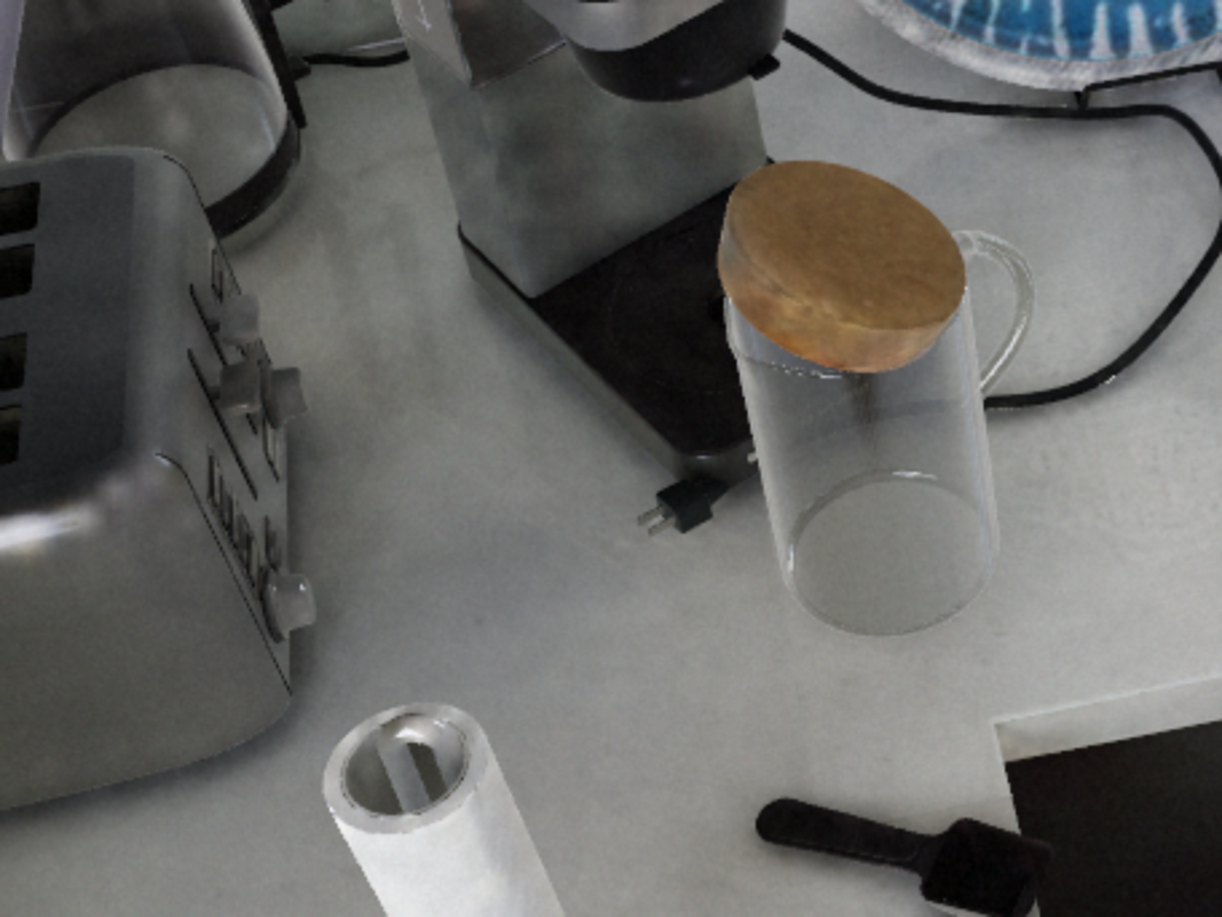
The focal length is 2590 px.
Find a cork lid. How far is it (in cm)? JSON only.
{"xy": [877, 301], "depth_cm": 114.8}
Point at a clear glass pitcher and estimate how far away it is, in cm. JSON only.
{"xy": [824, 443], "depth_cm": 119.1}
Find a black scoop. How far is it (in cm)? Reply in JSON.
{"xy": [963, 851], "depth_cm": 118.7}
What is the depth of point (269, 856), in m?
1.231
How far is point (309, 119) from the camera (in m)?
1.640
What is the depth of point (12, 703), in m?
1.203
